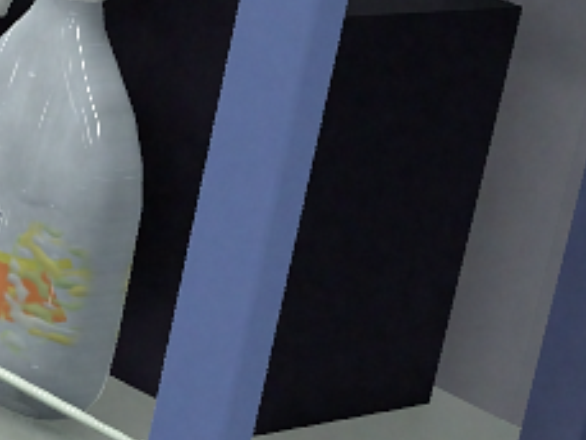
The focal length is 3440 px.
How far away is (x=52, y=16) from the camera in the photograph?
1.598m

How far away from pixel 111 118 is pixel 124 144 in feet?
0.045

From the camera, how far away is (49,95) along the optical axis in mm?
1595

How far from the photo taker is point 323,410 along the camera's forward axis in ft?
5.597

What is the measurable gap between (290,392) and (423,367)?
0.103 m

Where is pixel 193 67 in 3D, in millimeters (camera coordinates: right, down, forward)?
(-48, -73, 1659)

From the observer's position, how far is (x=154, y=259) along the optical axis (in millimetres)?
1686

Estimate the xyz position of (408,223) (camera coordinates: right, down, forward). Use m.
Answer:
(0.057, 0.002, 1.705)

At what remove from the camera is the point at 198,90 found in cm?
165.8

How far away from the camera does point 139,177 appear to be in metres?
1.606

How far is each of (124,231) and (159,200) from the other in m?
0.080

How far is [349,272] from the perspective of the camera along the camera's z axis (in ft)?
5.520

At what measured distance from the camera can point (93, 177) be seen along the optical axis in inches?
62.44

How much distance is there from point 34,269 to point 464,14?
25.1cm

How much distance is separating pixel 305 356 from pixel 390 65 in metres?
0.150

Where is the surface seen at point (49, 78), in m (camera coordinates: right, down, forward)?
(-0.113, -0.066, 1.596)

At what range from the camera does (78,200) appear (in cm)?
158.8

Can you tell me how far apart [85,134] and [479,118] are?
23.1 centimetres
